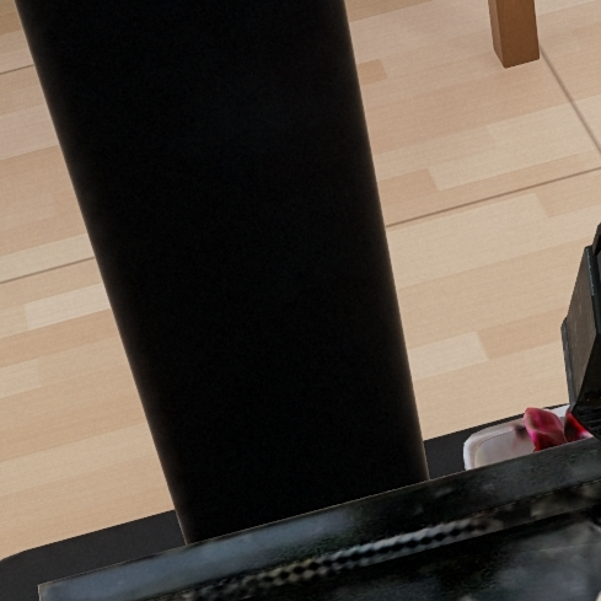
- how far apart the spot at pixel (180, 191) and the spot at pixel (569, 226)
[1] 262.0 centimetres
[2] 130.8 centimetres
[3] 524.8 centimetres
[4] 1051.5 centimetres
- [2]
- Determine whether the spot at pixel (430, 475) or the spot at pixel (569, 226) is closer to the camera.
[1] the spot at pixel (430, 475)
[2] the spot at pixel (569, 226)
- [1]
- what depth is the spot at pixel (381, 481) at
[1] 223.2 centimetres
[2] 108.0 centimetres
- [2]
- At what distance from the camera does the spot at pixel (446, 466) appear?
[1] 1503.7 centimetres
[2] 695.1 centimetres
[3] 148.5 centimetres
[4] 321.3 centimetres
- [3]
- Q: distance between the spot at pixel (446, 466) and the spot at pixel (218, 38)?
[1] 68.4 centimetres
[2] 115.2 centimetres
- [1]
